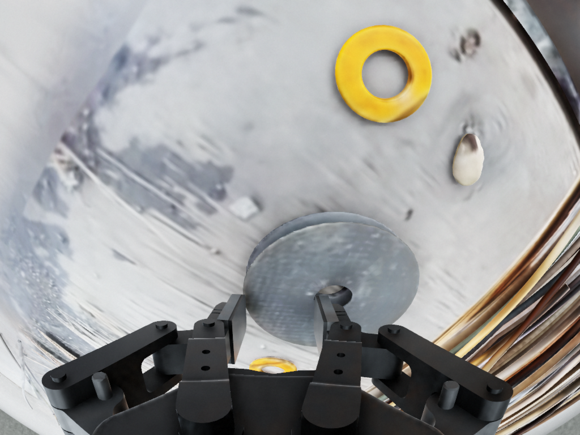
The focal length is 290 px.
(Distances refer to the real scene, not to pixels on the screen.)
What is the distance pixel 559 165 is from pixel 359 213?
12.9 cm

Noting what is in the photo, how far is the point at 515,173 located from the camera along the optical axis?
122 mm

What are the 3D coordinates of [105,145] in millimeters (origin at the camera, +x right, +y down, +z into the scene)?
(-95, -37, 125)

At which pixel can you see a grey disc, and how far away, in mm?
[380,298], 151 mm

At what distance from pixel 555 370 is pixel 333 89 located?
0.786ft

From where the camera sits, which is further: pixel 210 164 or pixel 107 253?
pixel 107 253

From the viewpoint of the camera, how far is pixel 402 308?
157 millimetres

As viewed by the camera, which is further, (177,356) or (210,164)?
(210,164)

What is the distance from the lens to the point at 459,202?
0.133 meters

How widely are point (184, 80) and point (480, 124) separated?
13.7 centimetres

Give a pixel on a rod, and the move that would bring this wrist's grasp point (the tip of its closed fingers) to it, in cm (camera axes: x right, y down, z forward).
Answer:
[510,427], offset (20.2, 13.6, 1.1)

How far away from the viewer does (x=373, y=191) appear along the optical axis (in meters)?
0.133

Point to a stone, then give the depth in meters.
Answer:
(464, 170), 0.114 meters

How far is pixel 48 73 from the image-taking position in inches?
4.02

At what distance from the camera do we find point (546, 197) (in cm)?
12.9

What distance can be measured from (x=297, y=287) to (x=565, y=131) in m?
0.178

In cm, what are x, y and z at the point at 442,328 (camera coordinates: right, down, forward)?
(11.8, 8.6, 19.2)

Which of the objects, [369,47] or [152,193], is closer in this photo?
[369,47]

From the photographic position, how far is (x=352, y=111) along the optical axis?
4.50 inches

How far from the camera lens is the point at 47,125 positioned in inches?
4.59

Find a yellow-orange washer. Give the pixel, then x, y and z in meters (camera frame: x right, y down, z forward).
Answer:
(386, 108), at (0.039, -0.044, 0.107)
